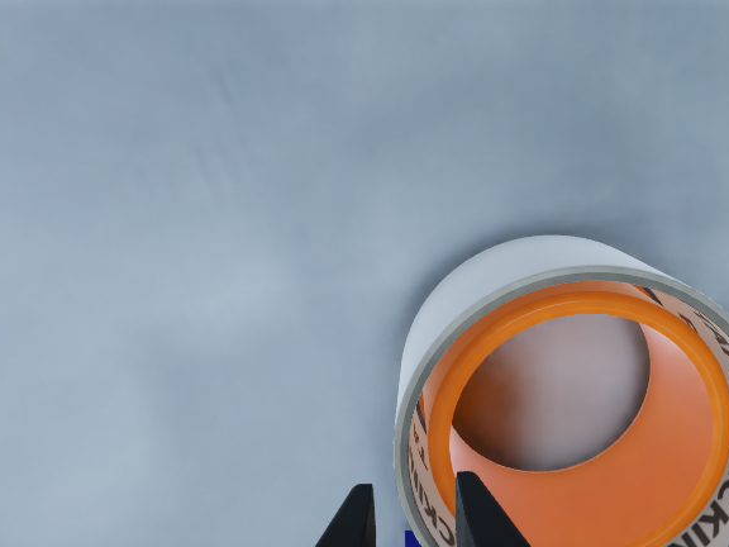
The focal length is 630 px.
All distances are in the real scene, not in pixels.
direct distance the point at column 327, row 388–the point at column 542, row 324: 65 mm
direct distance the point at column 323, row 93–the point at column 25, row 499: 150 mm
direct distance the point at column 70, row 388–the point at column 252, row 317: 57 mm
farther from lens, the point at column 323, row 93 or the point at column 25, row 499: the point at column 25, row 499
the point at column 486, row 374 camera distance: 182 mm
